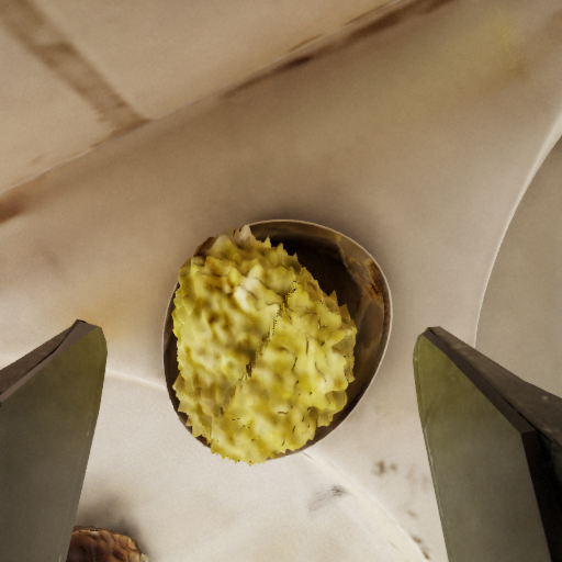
Compute the depth of the surface at (332, 265) in camera coordinates. Report lengths in centimetres. No need to be exact.
26 centimeters

Judging from the image, how far is the surface at (114, 164) from the yellow scrubber near (232, 312) (centimetres)? No need to be exact.
7 centimeters

How far away does the yellow scrubber near (232, 312) sit from the point where this was shot (centimetres)? No need to be exact.
22 centimeters

From where this photo was taken, how far away is the surface at (306, 103) (centimetres)? No need to be exact.
24 centimeters

Depth of the surface at (200, 427) from the viewer (centimetres)? No need to be exact.
24 centimeters

Distance between the surface at (265, 269) and the surface at (291, 377) please
Report lengths in centimetres. No need to be exact.
4 centimeters

